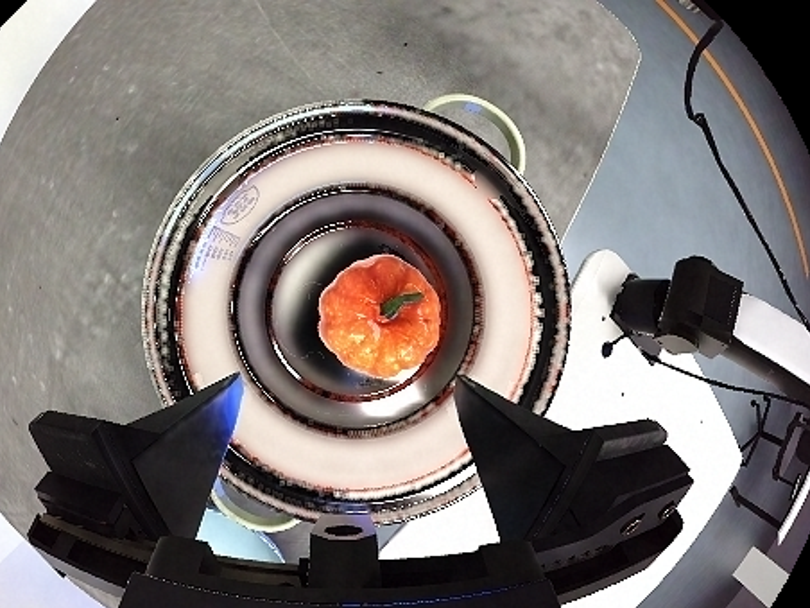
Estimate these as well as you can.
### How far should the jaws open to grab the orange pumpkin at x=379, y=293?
Approximately 7.2 cm.

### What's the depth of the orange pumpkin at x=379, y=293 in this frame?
Maybe 18.6 cm.

